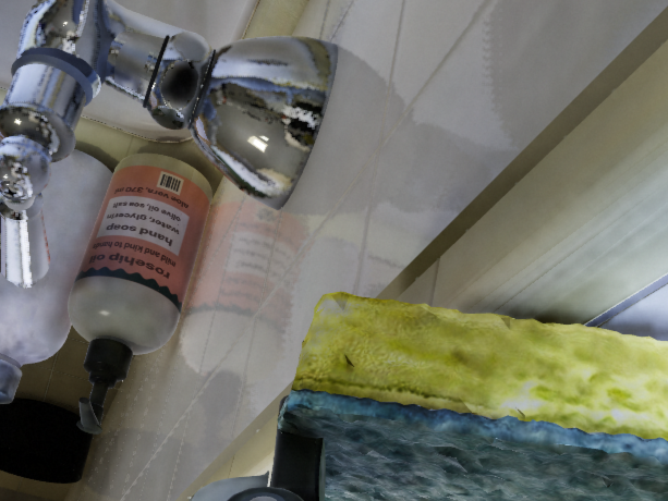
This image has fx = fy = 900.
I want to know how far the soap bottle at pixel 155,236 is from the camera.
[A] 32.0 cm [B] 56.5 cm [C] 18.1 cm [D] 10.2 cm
[B] 56.5 cm
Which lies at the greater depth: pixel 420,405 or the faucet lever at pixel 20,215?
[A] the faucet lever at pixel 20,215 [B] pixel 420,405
[A] the faucet lever at pixel 20,215
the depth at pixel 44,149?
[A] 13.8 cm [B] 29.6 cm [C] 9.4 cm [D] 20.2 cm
[B] 29.6 cm
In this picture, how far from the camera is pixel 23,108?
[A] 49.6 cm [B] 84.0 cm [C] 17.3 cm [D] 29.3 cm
[D] 29.3 cm
